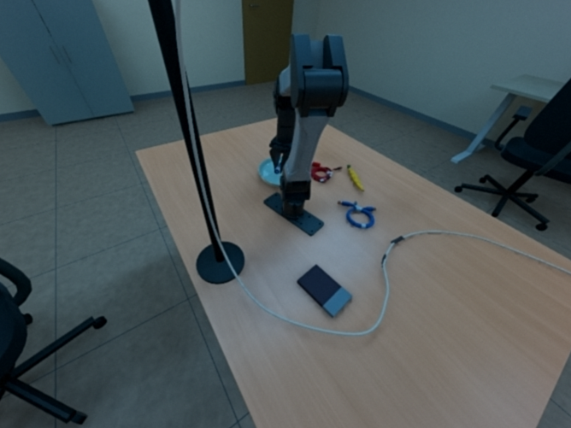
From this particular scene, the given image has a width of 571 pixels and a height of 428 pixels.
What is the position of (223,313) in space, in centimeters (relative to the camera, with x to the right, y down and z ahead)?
(-13.6, 21.5, 46.9)

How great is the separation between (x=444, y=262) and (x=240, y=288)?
540mm

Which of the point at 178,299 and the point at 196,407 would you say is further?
the point at 178,299

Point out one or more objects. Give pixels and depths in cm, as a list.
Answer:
- coiled blue usb cable [363, 226]: 67.1 cm
- dark rectangular block [318, 280]: 53.2 cm

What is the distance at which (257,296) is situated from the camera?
50.3 centimetres

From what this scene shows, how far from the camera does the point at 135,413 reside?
864mm

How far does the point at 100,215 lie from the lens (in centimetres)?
155.3

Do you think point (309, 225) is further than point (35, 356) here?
No

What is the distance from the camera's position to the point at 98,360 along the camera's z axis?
0.97 meters

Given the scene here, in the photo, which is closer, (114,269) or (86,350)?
(86,350)

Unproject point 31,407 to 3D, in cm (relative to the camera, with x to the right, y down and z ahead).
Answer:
(-104.0, 78.8, 83.8)

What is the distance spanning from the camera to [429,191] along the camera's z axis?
0.84m

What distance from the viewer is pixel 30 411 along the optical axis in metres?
0.83

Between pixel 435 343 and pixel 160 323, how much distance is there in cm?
118.3

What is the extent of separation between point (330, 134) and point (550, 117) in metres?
1.42

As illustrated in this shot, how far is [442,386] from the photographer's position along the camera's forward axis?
423 mm

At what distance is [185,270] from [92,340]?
51.6cm

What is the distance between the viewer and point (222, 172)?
816 millimetres
